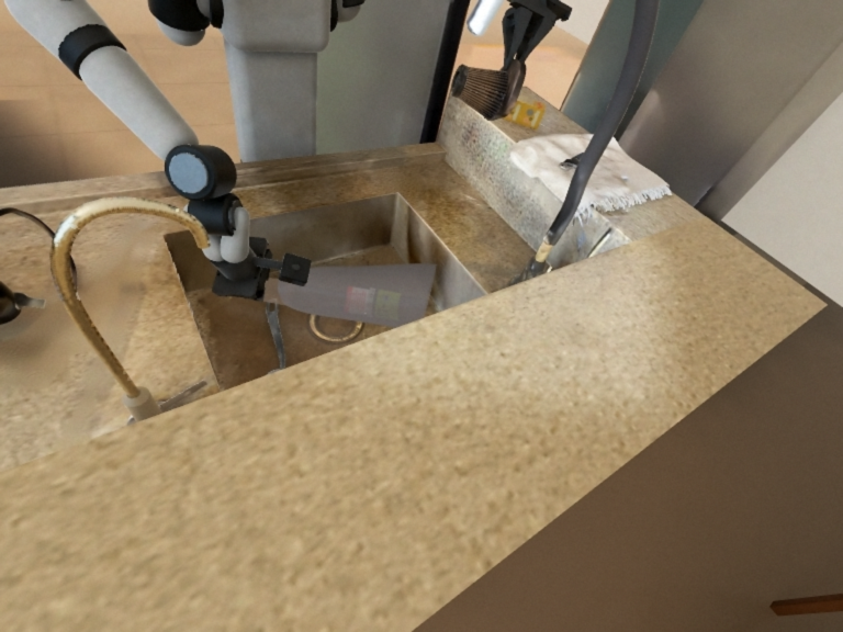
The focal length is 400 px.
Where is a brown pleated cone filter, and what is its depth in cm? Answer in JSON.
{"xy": [504, 88], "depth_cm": 62.1}
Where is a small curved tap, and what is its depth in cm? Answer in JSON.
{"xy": [80, 216], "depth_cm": 24.8}
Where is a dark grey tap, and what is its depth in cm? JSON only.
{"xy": [621, 93], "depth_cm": 46.3}
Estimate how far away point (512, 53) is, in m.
0.62
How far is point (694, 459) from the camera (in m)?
1.80
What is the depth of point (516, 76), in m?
0.61
